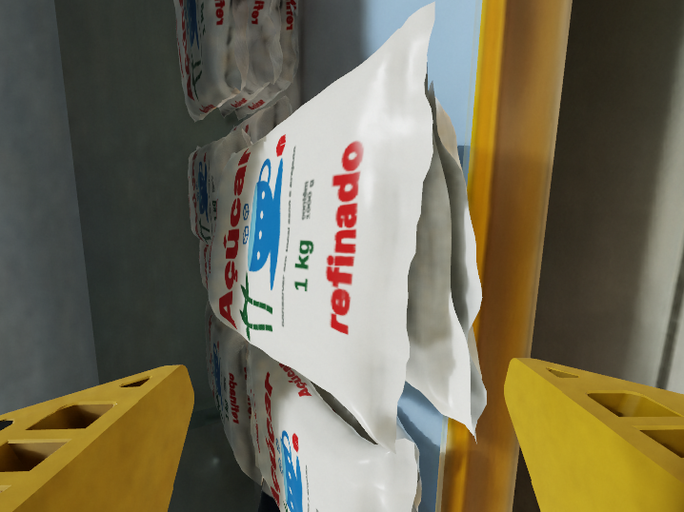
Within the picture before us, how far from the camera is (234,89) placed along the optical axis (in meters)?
0.35

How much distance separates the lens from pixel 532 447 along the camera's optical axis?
0.267 ft

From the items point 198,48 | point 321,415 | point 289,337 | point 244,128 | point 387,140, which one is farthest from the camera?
point 244,128

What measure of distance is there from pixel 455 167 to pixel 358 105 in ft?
0.15

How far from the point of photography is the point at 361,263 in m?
0.14

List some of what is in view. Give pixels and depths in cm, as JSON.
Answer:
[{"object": "white sugar bag", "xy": [348, 225], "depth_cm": 13.8}]

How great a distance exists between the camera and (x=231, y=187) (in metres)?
0.25

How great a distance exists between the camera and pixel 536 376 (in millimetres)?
79

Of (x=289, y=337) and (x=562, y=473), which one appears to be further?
(x=289, y=337)

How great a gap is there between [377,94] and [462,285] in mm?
86

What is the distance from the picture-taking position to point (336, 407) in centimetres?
25.1

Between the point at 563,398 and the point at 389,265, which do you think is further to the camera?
the point at 389,265

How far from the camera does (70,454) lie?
5.2 centimetres

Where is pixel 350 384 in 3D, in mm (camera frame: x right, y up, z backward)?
(3, -52, -137)

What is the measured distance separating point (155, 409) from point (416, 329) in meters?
0.10

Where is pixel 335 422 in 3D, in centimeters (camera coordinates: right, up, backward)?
(-0.4, -10.4, -21.0)

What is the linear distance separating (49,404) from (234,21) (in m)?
0.35

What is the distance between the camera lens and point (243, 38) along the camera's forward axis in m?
0.33
